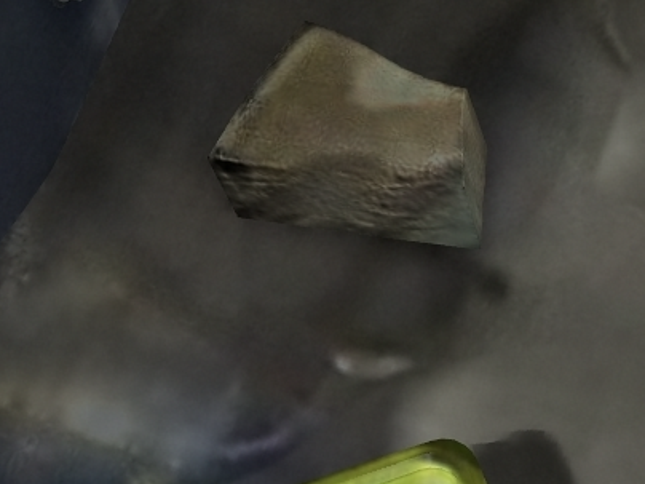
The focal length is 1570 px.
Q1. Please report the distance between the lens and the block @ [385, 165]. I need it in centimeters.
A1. 80.3 cm

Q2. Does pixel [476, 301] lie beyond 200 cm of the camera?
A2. no

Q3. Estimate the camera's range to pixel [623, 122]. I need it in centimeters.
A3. 87.3 cm

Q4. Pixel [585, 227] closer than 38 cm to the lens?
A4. no

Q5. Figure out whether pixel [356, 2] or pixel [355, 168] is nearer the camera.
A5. pixel [355, 168]

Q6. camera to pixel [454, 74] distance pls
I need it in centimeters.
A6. 90.6 cm

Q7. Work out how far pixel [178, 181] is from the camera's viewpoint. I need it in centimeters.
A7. 90.5 cm

